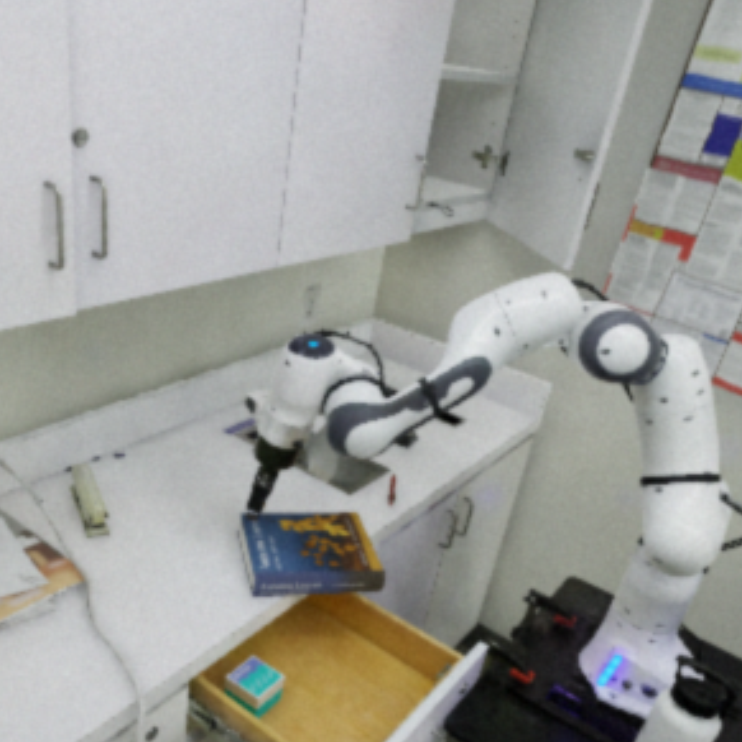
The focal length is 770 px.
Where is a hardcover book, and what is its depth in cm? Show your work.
Position in the image: (345, 552)
Edge pixels: (242, 554), (376, 554)
Span in the image = 376 - 242 = 134 px
Actual span: about 24.6 cm
Distance = focal length * actual span / span in the image = 770 * 24.6 / 134 = 141.4 cm
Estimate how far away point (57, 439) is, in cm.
156.0
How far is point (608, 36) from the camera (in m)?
1.516
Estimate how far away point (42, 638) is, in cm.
118.6
